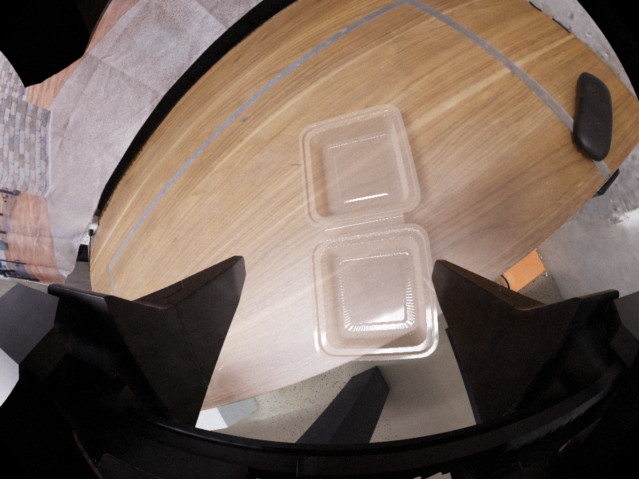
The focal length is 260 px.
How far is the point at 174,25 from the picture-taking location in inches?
13.79

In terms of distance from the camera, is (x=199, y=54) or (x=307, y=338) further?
(x=199, y=54)

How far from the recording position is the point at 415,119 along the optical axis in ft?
1.02

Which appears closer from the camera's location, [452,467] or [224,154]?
[452,467]

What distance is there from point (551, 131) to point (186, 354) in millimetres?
435

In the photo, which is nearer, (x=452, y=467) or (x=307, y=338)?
(x=452, y=467)

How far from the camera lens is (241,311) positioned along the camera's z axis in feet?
1.25

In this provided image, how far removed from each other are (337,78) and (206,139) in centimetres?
29.0

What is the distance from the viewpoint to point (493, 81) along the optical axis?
0.881 feet

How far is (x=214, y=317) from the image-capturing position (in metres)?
0.08

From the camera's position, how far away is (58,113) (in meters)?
0.33

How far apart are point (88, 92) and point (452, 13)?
2.554 ft

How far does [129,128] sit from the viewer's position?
1.647 feet

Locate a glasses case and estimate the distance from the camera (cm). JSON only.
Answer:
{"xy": [591, 133], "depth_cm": 17.8}

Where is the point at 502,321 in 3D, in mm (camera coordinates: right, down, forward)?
(56, 25, 63)

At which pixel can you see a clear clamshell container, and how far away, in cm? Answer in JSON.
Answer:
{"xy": [390, 258], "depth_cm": 30.2}

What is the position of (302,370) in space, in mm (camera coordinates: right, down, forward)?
(-24, 183, 329)

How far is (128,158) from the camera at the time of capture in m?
0.60

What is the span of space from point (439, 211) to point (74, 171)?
874 millimetres
